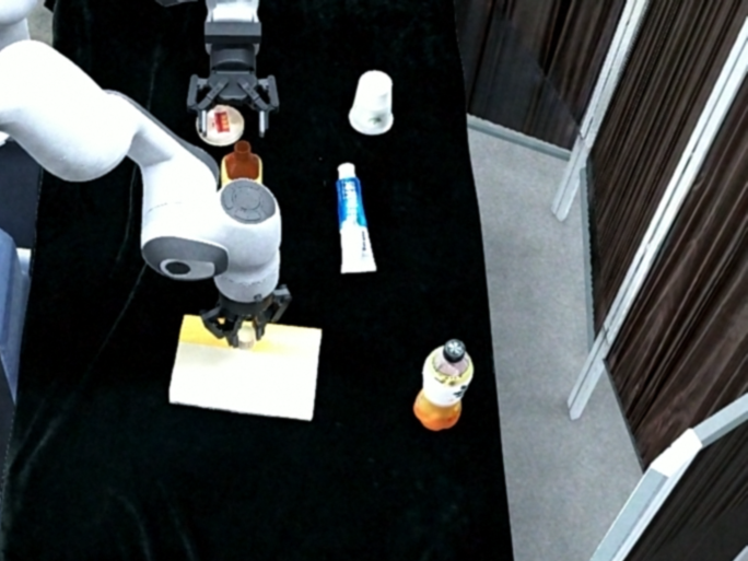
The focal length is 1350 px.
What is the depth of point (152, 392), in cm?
200.8
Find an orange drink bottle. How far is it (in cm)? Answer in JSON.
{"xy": [444, 406], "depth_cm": 193.5}
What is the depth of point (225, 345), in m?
2.046
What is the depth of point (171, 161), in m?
1.733
